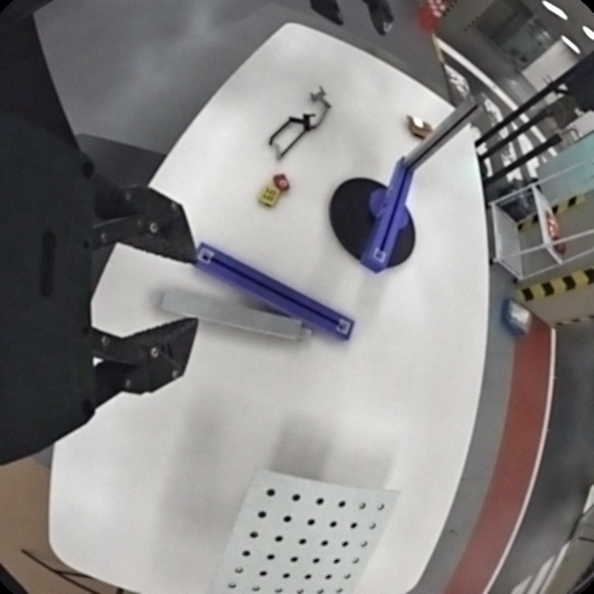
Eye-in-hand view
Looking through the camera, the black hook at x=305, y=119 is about 38.6 centimetres away.
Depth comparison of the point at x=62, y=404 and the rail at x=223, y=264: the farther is the rail at x=223, y=264.
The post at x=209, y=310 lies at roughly 28.7 centimetres from the camera.
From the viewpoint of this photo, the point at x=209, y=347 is 29.8 centimetres away.
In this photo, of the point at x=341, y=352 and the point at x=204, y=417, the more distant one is the point at x=341, y=352.
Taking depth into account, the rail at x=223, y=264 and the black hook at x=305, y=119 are 27.2 centimetres apart.
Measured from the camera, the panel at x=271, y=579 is 18.2 centimetres away.
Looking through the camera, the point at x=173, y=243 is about 14.4 centimetres away.
